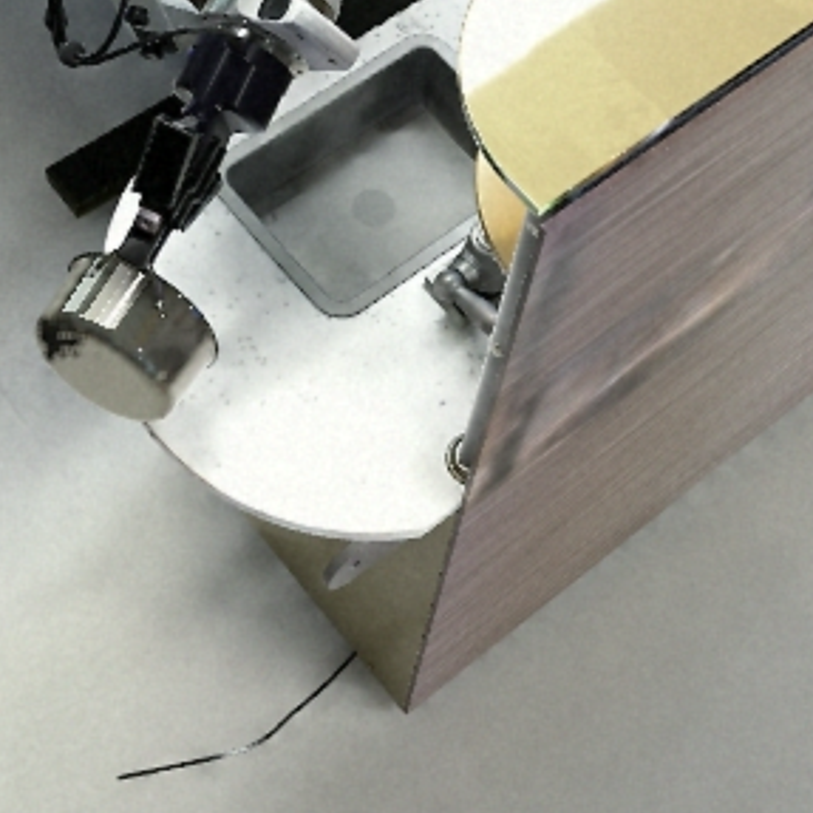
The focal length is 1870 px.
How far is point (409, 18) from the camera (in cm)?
164.8
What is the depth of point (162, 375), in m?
1.317
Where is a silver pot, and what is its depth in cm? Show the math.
Position in the image: (162, 347)
Edges: (62, 283), (186, 392)
Apparent size = √((186 − 62)² + (392 − 283)²) = 165 px
Physical size ≈ 11.9 cm
Distance = focal length × physical size / apparent size = 1870 × 11.9 / 165 = 134.9 cm
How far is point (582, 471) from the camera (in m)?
1.605
